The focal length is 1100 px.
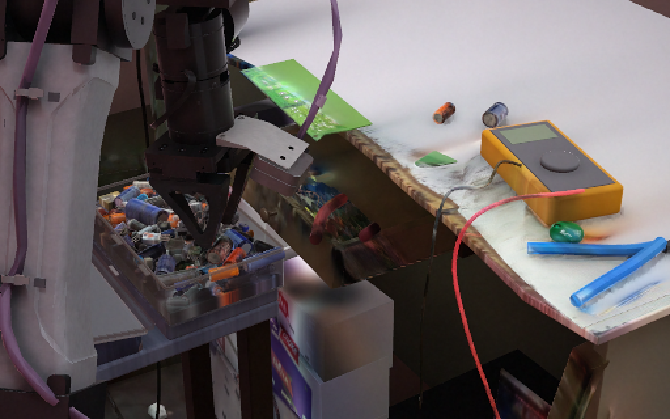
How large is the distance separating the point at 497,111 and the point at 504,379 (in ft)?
1.283

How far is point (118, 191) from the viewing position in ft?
3.604

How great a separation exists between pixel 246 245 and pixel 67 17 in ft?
1.382

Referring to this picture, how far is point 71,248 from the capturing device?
61.9 cm

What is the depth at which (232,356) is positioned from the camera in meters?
1.717

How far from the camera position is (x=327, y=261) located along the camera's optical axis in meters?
1.174

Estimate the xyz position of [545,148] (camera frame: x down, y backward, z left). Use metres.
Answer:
(-0.053, -0.962, -0.184)

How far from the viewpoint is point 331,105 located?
3.617 feet

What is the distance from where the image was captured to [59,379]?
0.604 metres

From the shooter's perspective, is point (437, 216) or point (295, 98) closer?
point (437, 216)

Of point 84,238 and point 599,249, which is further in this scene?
point 599,249

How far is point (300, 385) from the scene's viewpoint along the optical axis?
1.473m

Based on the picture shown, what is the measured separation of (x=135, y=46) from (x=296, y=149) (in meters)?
0.310

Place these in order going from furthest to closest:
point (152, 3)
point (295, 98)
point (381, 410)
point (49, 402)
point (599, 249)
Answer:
point (381, 410)
point (295, 98)
point (599, 249)
point (152, 3)
point (49, 402)

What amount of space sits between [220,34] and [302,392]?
0.694 m

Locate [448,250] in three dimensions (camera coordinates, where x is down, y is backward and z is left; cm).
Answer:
(4.7, -123.9, -12.8)

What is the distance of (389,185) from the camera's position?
135.6 cm

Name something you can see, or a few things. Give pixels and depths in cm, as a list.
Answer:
- blue pliers (660, 245): 85.8 cm
- green circuit board (295, 83): 115.0 cm
- small green board (424, 161): 99.9 cm
